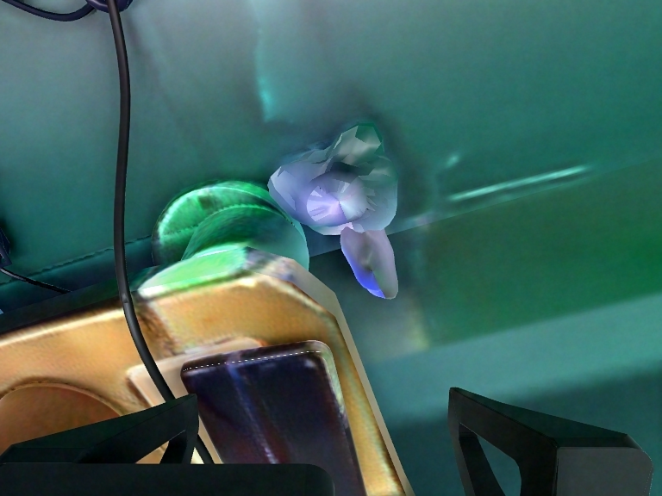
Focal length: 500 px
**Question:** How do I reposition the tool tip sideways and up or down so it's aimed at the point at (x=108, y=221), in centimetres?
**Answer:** left: 12.1, then up: 4.6

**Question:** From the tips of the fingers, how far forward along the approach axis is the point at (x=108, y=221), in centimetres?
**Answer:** 11.3

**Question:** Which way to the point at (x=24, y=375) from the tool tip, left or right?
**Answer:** left

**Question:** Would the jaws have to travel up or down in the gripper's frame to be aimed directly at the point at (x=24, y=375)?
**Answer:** down

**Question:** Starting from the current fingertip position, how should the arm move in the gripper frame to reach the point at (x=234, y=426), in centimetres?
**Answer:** left: 4.4, then down: 4.5, then forward: 5.6

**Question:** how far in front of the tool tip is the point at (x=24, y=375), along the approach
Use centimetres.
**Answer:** 5.5

